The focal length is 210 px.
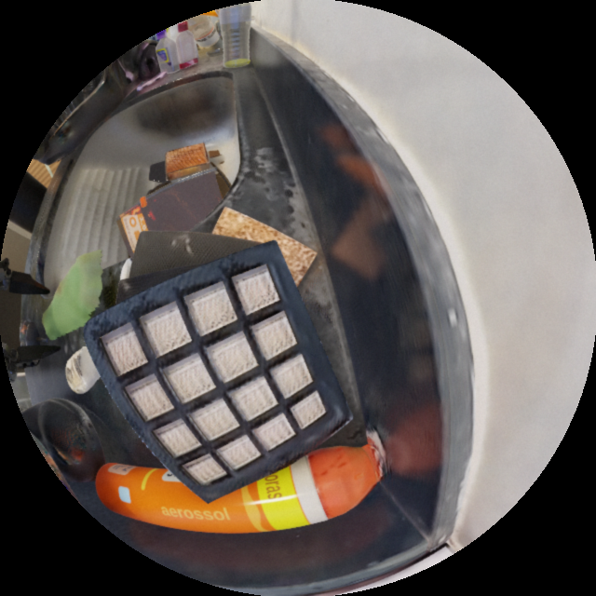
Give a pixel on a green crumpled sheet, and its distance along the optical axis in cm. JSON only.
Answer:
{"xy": [69, 299], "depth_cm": 11.1}

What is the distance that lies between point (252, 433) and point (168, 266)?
0.124 meters

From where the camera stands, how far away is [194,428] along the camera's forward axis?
8.2cm

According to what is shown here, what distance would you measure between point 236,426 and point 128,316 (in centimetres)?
7.9

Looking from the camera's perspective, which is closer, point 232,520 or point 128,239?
point 232,520

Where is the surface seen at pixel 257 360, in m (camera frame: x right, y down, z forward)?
(-0.021, 0.032, 0.102)

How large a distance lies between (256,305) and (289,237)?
8.0 cm

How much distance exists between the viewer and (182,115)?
33.2cm

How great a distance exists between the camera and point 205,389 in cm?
9.0

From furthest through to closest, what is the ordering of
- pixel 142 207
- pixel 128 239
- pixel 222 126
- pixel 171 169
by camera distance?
pixel 222 126, pixel 171 169, pixel 128 239, pixel 142 207

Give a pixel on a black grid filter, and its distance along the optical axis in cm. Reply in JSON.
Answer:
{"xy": [235, 336], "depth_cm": 10.0}

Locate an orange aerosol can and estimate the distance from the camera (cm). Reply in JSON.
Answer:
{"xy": [323, 480], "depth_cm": 8.9}

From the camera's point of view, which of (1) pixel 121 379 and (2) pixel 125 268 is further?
(2) pixel 125 268

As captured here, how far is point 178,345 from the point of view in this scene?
0.086 metres

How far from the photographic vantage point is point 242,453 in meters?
0.094

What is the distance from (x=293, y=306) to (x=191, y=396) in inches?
2.88

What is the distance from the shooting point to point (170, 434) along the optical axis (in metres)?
0.078

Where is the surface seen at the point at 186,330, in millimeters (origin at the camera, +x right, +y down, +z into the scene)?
(-54, 15, 89)

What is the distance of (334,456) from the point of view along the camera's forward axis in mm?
106

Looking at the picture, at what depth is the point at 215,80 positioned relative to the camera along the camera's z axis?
26.3 centimetres
